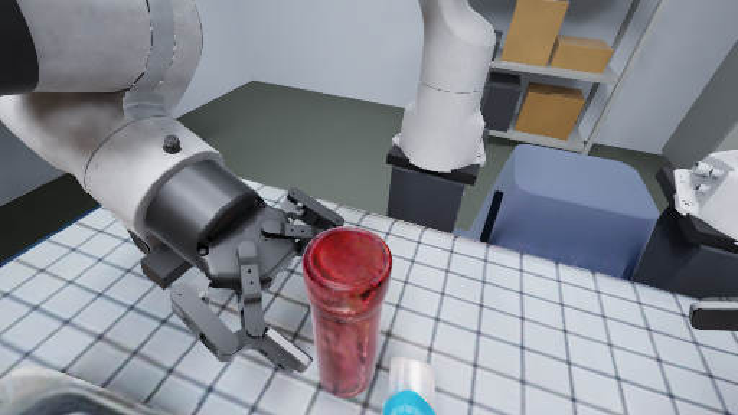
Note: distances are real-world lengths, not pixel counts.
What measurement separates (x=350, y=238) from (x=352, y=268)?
28mm

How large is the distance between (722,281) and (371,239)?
627 mm

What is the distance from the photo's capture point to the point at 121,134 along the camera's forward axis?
233mm

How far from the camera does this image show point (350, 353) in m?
0.256

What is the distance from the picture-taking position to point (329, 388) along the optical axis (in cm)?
30.4

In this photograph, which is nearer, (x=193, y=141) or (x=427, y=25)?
(x=193, y=141)

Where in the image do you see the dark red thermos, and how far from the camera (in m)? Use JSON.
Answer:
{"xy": [350, 365], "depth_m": 0.268}

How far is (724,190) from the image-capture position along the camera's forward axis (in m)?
0.491

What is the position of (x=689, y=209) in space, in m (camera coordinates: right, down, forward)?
(0.518, 0.003, 0.532)

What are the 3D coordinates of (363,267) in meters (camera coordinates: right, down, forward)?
(-0.003, 0.040, 0.218)

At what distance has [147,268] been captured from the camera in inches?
11.05

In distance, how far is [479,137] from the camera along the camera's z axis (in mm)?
588

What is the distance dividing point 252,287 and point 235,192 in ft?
0.238

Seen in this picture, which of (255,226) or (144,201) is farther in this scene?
(255,226)

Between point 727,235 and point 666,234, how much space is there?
0.102m

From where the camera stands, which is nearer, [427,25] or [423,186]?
[427,25]

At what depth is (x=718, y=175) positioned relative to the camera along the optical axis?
1.683ft

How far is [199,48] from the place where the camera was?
0.848 feet
